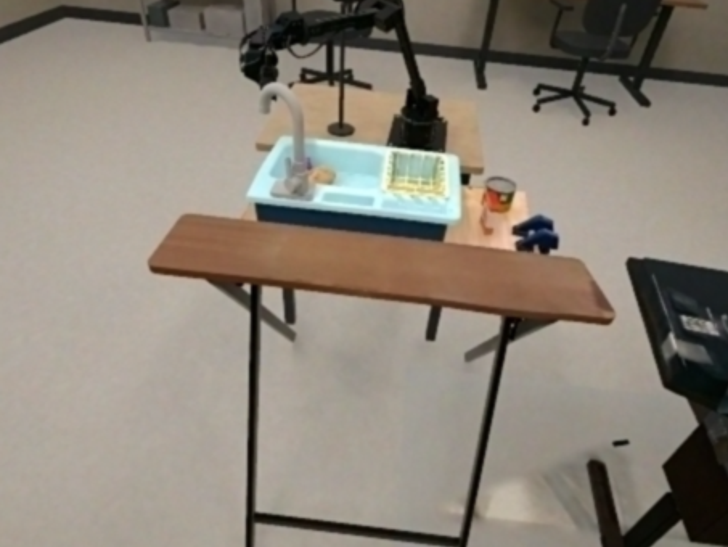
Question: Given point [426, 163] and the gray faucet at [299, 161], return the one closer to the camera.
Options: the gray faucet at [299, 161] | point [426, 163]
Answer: the gray faucet at [299, 161]

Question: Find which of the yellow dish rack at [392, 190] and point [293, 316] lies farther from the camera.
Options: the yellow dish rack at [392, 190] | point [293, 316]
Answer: point [293, 316]

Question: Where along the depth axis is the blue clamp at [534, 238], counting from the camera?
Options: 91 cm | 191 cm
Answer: 91 cm

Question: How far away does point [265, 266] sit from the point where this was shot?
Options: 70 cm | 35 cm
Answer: 70 cm

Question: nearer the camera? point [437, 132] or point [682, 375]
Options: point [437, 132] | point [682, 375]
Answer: point [682, 375]

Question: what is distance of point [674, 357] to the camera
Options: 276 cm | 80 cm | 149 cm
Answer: 80 cm

